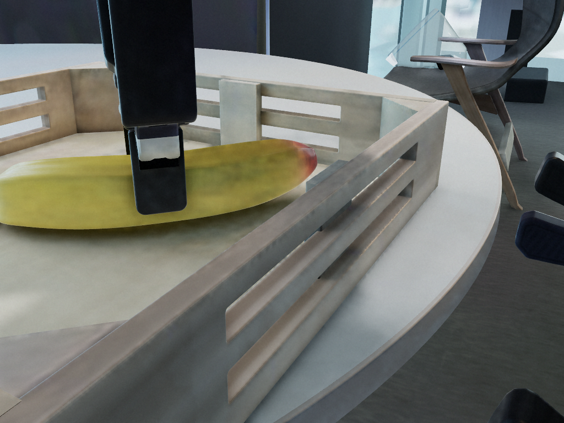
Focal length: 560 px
From where the picture was taken, pixel column 168, row 284 is about 23.3 cm away.
The estimated depth of pixel column 422, row 298 from the camera is 23.3 cm.
The actual distance between pixel column 168, row 284 and pixel column 198, row 34 is close to 191.3 cm.
From where the picture was taken, pixel column 198, row 34 is about 201.0 cm away.
Comparing pixel column 62, row 317 and pixel column 0, row 4, the more distant object is pixel column 0, row 4.
Measured from the camera, pixel column 500, row 417 is 14.6 cm away.
